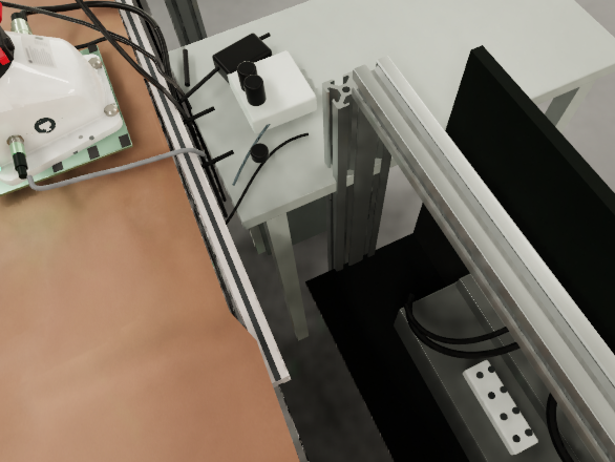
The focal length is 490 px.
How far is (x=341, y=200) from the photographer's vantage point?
679mm

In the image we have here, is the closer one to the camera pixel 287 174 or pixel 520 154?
pixel 520 154

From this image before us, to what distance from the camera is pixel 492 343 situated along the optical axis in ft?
2.44

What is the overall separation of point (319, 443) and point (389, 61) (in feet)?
3.12

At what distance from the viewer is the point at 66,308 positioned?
20.96 inches

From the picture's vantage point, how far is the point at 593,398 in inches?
13.16

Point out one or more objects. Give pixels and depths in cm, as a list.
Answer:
- grey cable [59, 185]: 56.6 cm

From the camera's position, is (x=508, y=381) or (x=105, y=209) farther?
(x=508, y=381)

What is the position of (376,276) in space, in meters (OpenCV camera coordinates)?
(0.125, 0.083, 0.898)

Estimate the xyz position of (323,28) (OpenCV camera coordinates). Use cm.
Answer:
(2.5, -31.3, 76.4)

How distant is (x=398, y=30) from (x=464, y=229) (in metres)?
0.47

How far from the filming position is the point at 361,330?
0.85 m

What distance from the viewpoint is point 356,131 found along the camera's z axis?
1.877ft

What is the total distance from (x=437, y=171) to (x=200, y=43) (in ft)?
1.64

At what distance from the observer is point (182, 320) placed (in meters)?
0.52

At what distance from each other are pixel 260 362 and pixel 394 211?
99.6 cm

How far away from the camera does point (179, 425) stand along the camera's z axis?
47.2cm

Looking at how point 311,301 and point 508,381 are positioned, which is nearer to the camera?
point 508,381
